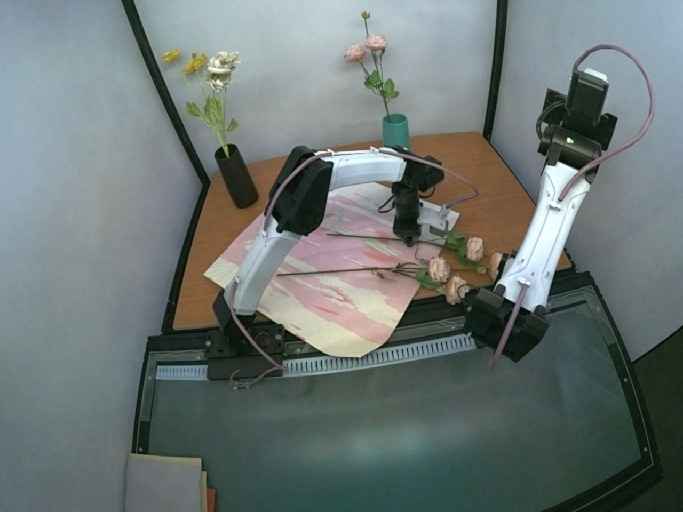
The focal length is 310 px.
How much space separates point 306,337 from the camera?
68.1 centimetres

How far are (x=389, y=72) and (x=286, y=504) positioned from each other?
4.127 ft

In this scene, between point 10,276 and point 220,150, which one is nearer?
point 10,276

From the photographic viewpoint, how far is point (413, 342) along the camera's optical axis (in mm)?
651

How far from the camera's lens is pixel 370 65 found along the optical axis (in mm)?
937

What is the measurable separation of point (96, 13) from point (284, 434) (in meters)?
1.193

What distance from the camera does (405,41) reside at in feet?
2.853

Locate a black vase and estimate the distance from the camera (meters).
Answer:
(238, 190), 0.943 meters

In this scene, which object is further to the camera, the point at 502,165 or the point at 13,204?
the point at 502,165

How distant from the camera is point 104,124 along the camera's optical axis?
61.8 cm

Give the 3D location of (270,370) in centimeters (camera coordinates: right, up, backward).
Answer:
(-15.1, -24.5, -62.7)

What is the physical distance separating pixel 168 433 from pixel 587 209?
3.959 ft

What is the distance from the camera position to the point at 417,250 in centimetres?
80.3

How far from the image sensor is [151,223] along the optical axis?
0.837 m

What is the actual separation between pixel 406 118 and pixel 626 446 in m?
1.027

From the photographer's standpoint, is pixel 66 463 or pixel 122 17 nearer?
pixel 66 463

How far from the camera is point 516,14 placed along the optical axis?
698 millimetres

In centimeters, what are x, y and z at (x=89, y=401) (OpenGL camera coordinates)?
(-53.7, -31.1, -46.4)
